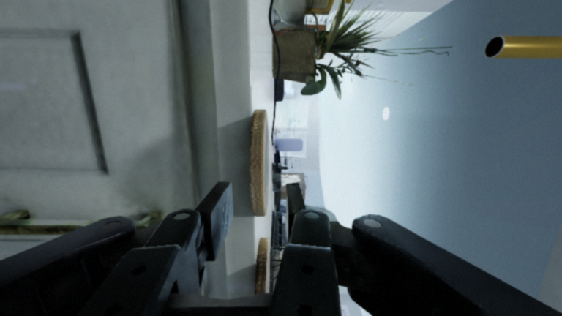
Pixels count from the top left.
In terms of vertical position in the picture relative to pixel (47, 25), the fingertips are further down.
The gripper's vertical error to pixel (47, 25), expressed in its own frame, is 11 cm up.
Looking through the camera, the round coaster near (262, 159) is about 16 cm away.
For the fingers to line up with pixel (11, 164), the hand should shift 25 cm to the left.
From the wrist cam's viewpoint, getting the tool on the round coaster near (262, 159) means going up.
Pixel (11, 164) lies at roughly 21 cm from the camera.
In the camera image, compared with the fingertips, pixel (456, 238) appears lower.
